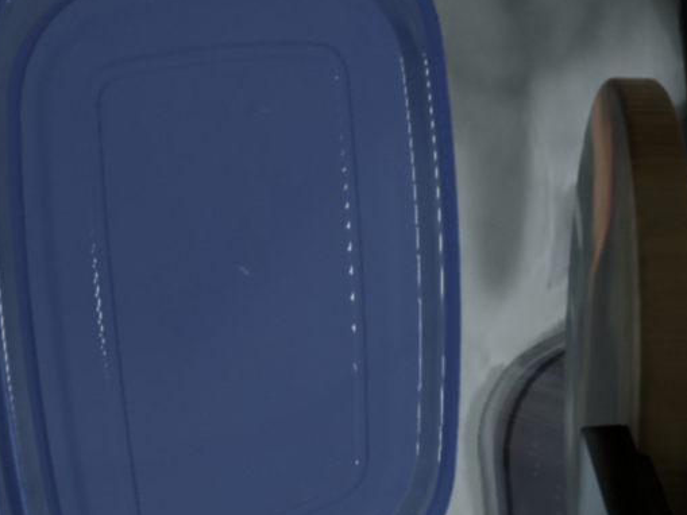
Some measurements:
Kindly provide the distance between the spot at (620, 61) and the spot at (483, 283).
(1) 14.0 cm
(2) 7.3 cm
2
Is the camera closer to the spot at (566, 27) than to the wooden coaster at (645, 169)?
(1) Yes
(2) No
2
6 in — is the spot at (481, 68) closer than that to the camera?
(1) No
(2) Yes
1
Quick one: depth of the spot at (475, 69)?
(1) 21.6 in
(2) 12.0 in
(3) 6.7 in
2
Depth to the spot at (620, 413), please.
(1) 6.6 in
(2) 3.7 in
1
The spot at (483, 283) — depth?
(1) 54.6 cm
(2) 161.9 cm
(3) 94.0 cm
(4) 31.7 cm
4
